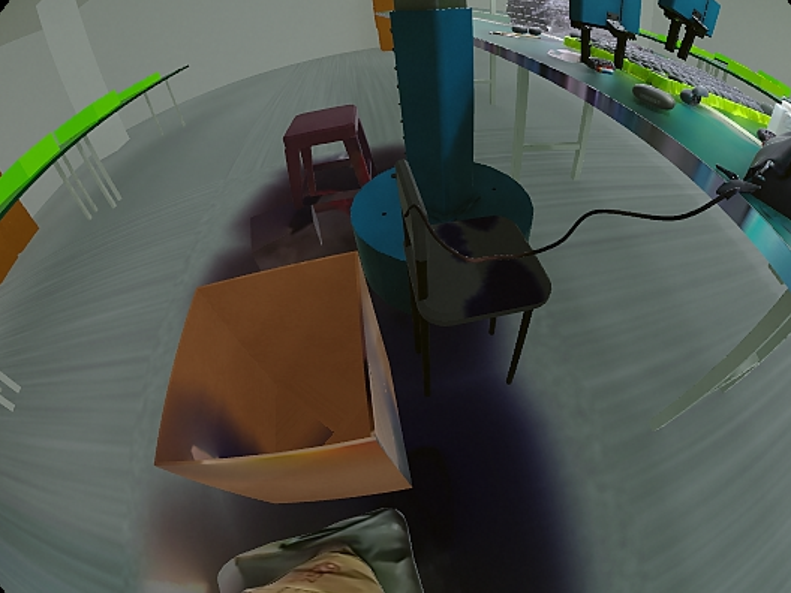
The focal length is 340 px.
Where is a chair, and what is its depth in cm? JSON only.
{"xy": [492, 285], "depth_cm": 57.2}
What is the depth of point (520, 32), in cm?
78.5
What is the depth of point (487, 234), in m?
0.657
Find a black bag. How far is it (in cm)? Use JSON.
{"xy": [758, 183], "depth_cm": 18.1}
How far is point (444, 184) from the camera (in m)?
0.841
